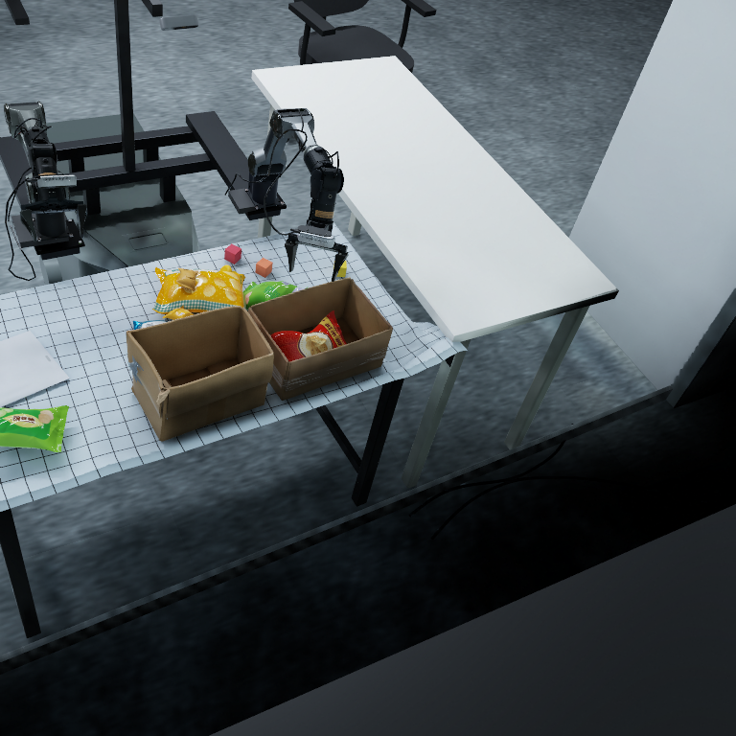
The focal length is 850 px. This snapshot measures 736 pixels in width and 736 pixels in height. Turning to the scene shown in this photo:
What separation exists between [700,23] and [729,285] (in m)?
0.903

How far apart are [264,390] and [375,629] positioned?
93.1cm

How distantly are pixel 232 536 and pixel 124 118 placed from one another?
1304 millimetres

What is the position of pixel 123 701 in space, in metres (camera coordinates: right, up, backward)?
(-0.662, -0.900, -2.285)

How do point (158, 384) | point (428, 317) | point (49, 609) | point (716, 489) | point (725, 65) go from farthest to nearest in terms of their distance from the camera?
point (428, 317), point (716, 489), point (725, 65), point (49, 609), point (158, 384)

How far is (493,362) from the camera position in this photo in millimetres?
3410

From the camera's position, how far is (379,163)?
109.25 inches

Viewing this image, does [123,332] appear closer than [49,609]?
Yes

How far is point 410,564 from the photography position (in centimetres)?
271.9

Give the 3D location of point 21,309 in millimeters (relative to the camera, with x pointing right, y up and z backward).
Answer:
(-887, 151, -2165)

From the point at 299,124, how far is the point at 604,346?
1.981 m

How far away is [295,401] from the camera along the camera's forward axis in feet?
6.942

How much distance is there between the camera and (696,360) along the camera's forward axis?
10.647 ft

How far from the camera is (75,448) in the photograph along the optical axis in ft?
6.268

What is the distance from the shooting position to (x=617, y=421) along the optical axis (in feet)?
10.858

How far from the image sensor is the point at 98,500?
2681 millimetres

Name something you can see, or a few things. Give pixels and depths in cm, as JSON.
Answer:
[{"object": "green snack bag", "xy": [44, 427], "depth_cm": 186.4}, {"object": "brown cardboard box", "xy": [232, 371], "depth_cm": 191.0}]

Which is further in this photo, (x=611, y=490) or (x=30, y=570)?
(x=611, y=490)
